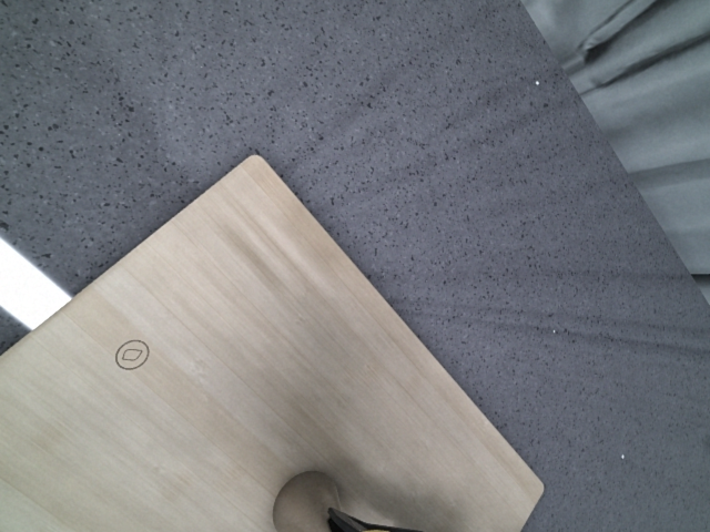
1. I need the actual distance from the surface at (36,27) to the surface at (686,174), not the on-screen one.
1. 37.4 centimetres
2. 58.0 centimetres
2
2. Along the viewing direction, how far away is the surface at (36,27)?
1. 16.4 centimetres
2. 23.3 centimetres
2
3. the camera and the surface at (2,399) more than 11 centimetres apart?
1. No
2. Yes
2
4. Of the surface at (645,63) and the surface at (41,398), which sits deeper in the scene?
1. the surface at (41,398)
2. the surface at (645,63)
2
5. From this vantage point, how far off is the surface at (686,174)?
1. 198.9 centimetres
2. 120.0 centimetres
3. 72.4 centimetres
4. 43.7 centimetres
4
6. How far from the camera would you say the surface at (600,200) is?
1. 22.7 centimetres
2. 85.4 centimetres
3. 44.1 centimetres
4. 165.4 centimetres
3
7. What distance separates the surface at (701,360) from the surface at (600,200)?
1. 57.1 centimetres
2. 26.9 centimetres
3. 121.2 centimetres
2
